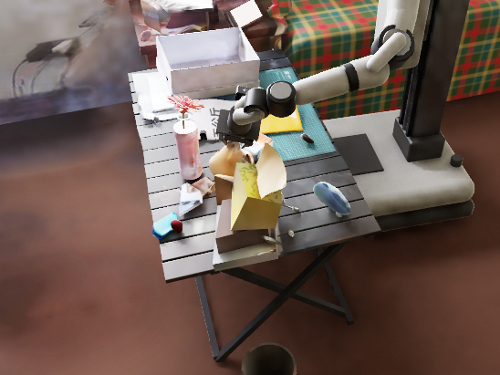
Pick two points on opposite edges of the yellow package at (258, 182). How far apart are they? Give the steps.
Real span ≈ 17.0 cm
Opposite edges: (257, 228), (260, 155)
Apparent span = √((260 − 257)² + (228 − 155)²) = 73 px
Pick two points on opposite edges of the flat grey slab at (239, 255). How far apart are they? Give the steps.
Real span ≈ 14.3 cm
Opposite edges: (213, 253), (274, 259)
Apparent span = √((274 − 213)² + (259 − 253)²) = 61 px
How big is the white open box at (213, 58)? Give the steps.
Real span ≈ 29.6 cm
Opposite edges: (160, 65), (256, 53)
Apparent span = √((256 − 160)² + (65 − 53)²) = 97 px
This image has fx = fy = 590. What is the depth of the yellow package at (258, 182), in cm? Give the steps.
Depth = focal length × real span ÷ apparent span = 590 × 17.0 ÷ 73 = 137.4 cm
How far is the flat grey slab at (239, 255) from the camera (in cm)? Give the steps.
Depth = focal length × real span ÷ apparent span = 590 × 14.3 ÷ 61 = 138.3 cm
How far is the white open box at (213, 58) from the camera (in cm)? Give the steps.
Depth = focal length × real span ÷ apparent span = 590 × 29.6 ÷ 97 = 180.0 cm
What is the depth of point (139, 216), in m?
2.118
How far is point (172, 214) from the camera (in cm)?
147.9
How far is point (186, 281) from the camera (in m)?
1.914
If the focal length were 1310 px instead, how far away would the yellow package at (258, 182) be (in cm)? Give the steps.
Depth = focal length × real span ÷ apparent span = 1310 × 17.0 ÷ 73 = 305.1 cm
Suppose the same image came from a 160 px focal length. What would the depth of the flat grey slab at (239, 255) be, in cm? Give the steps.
Depth = focal length × real span ÷ apparent span = 160 × 14.3 ÷ 61 = 37.5 cm
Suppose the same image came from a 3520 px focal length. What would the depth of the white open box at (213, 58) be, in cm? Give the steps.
Depth = focal length × real span ÷ apparent span = 3520 × 29.6 ÷ 97 = 1074.1 cm
